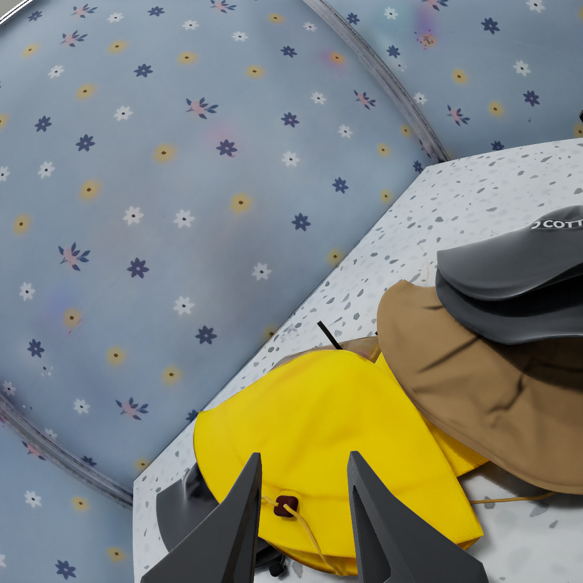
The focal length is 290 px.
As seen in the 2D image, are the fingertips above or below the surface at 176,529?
above
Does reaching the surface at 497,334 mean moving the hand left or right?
right
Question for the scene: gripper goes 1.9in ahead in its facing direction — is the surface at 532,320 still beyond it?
yes
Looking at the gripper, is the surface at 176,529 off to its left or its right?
left
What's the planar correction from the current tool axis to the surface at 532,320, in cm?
16.9 to the right, 3.1 up
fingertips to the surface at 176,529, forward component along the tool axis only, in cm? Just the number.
7.8
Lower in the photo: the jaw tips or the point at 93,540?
the point at 93,540
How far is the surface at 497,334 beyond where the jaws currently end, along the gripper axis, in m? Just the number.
0.078
